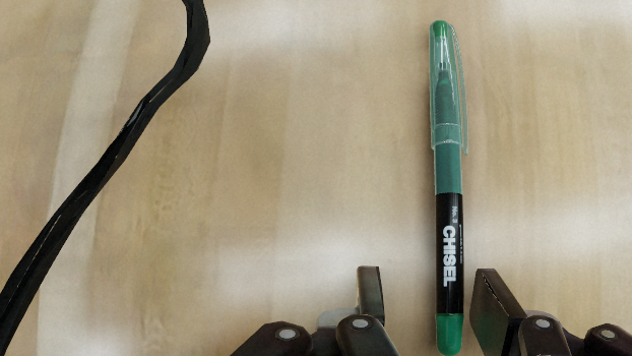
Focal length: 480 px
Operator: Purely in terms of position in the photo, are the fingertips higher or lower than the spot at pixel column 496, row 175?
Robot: lower
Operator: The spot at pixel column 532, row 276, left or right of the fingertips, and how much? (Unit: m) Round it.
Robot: right 0.04 metres
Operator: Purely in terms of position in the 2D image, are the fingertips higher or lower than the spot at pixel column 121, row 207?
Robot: lower
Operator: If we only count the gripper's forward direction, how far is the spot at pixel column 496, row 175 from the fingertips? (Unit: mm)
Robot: about 29 millimetres
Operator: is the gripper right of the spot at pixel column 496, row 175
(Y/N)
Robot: N
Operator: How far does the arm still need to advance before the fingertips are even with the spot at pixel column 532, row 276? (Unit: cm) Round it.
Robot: about 1 centimetre
